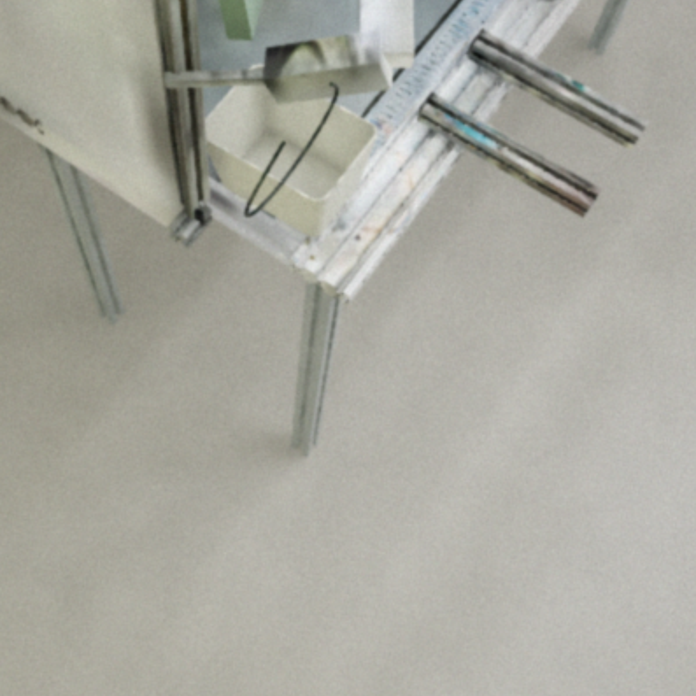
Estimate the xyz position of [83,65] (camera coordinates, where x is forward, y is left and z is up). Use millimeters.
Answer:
(1112, 292, 313)

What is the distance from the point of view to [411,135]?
1.344 metres

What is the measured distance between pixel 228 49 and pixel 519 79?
38.9 centimetres

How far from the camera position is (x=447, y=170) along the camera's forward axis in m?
1.350

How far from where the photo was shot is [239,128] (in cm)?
126.8

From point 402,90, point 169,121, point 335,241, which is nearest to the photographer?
point 169,121

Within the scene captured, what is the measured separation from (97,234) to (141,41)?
765 mm

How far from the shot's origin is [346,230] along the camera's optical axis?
50.46 inches

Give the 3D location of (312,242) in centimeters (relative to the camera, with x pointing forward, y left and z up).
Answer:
(127.3, 4.5, 13.3)

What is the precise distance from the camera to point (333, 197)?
1190 mm

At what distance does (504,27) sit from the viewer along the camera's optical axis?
142.3 cm

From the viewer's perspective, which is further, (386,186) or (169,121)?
(386,186)

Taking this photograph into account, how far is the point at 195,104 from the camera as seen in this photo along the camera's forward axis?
1088mm

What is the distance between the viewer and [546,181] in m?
1.298

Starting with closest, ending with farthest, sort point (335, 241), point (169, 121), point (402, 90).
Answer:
point (169, 121) < point (335, 241) < point (402, 90)

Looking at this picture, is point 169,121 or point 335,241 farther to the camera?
point 335,241

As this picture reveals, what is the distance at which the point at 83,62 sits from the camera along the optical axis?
3.627ft

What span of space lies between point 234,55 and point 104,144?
0.780 feet

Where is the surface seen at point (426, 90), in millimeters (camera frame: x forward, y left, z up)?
(1371, -103, 343)

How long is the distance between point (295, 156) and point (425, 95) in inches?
7.93

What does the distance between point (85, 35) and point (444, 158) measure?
1.634 ft

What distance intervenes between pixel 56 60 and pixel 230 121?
0.218 metres
